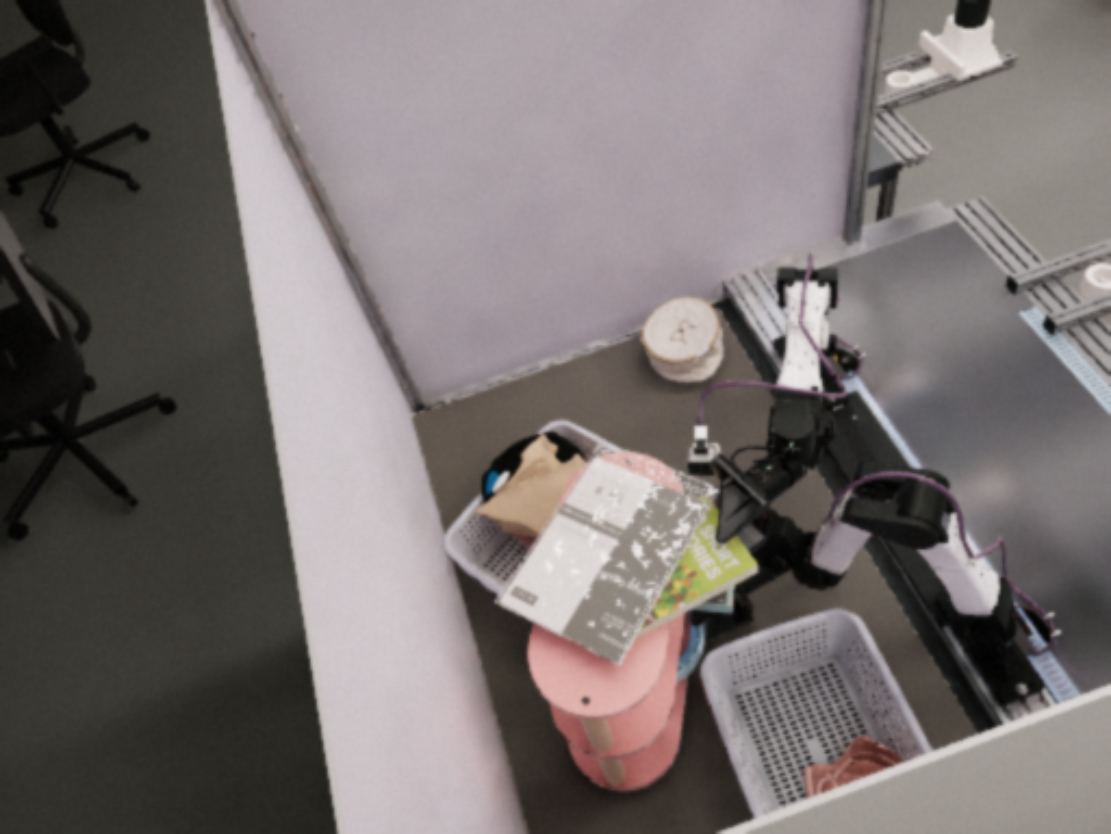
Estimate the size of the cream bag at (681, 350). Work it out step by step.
True span ≈ 17.2 cm
Edges: (681, 298), (681, 381)
Span in pixels = 381 − 298 = 83 px
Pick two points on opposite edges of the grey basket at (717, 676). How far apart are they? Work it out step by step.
True span ≈ 27.2 cm
Edges: (722, 738), (891, 674)
Span in pixels = √((891 − 722)² + (738 − 674)²) = 181 px
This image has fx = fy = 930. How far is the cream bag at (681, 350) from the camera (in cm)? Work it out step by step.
Distance from the camera = focal length × true span ÷ span in pixels = 930 × 17.2 ÷ 83 = 192.7 cm
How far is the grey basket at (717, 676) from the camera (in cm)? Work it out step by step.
Distance from the camera = focal length × true span ÷ span in pixels = 930 × 27.2 ÷ 181 = 139.8 cm
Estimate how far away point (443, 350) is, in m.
1.968
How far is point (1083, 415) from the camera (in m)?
1.715
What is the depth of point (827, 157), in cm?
190.0
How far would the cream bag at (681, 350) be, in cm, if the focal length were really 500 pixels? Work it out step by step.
Distance from the camera = focal length × true span ÷ span in pixels = 500 × 17.2 ÷ 83 = 103.6 cm
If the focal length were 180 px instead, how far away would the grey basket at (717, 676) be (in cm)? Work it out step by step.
Distance from the camera = focal length × true span ÷ span in pixels = 180 × 27.2 ÷ 181 = 27.0 cm
